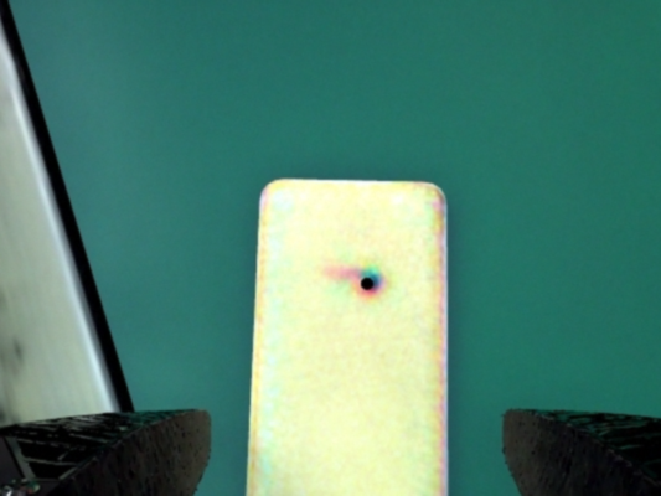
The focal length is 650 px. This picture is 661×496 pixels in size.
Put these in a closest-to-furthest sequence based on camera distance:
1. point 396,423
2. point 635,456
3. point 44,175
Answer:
point 635,456, point 396,423, point 44,175

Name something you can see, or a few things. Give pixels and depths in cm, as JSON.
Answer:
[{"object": "cream phone back cover", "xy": [356, 275], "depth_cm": 16.6}]

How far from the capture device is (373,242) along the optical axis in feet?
0.549

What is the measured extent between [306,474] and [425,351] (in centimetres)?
4.2

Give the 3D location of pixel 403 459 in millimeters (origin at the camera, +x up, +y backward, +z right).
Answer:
(-52, -158, 18)

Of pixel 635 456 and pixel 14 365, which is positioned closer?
pixel 635 456

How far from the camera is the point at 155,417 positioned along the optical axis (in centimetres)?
12.4

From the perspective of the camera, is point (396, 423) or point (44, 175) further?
point (44, 175)

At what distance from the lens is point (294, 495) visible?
0.157m

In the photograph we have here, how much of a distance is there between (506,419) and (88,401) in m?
0.105

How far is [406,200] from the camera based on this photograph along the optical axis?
6.65 inches

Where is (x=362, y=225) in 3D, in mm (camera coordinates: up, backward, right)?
(6, -168, 8)

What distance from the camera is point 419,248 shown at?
0.167m

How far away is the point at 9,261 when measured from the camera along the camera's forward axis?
0.176 meters

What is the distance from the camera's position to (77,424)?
0.113 m

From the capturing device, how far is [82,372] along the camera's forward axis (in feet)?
0.558

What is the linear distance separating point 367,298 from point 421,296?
0.014 meters

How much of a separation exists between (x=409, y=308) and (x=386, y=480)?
0.139 ft
